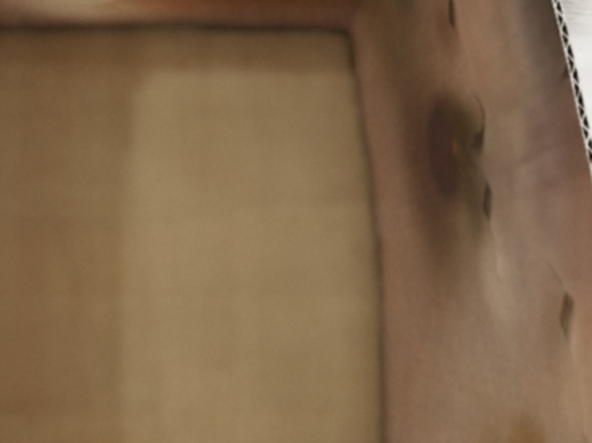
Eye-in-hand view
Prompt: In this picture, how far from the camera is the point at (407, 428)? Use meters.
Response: 0.510 m

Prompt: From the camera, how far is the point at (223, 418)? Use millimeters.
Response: 568 mm

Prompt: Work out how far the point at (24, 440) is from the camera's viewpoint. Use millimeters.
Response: 559 mm

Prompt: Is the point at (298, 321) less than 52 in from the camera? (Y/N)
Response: Y

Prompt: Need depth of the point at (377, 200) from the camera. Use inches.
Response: 22.4 in

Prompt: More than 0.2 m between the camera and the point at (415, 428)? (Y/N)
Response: Y

